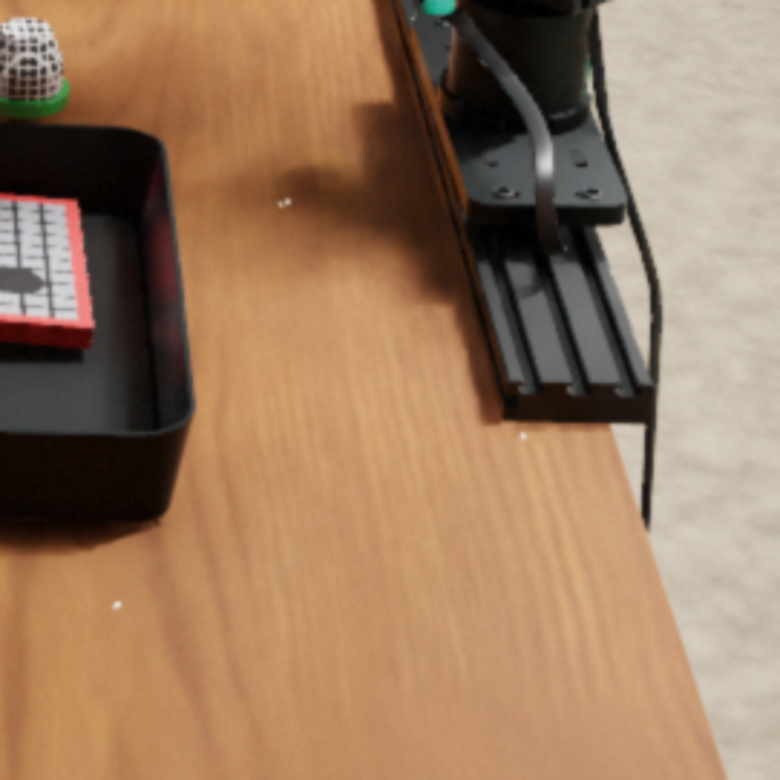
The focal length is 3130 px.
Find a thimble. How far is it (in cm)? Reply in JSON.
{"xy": [38, 82], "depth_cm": 150.9}
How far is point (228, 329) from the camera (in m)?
1.342
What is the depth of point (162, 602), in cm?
116.1
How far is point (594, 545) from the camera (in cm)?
120.6
